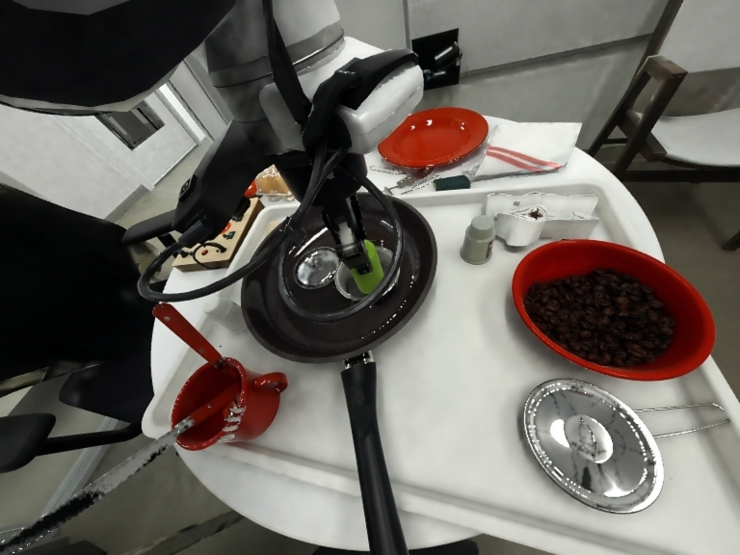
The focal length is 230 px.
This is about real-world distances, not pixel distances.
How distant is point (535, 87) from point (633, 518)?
1593 mm

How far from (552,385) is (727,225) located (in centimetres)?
162.3

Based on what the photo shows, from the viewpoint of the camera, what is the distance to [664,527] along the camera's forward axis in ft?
0.623

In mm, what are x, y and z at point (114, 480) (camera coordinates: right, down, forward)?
(-220, 175, 200)

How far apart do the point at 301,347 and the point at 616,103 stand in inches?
70.97

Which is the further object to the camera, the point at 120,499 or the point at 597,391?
the point at 120,499

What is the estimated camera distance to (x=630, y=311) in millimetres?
253

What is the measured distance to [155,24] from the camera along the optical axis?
0.248ft

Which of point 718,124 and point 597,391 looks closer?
point 597,391

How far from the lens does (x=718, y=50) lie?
840mm

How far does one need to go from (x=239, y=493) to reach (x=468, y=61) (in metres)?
1.639

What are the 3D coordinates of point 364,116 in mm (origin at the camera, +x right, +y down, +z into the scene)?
(-3, -81, 116)

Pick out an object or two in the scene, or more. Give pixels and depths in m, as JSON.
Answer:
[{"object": "round metal lid", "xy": [610, 444], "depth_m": 0.203}, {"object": "red striped cloth", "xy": [511, 155], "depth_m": 0.433}, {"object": "utensil", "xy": [103, 488], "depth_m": 0.194}, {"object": "red bowl", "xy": [700, 320], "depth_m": 0.217}, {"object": "chair", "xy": [688, 27], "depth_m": 0.829}]

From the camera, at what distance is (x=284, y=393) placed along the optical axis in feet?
1.049

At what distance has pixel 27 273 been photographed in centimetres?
66.0

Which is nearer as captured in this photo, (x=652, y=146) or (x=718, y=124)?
(x=652, y=146)

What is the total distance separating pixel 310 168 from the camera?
0.566 feet

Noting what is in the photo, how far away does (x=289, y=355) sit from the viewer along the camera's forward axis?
288mm
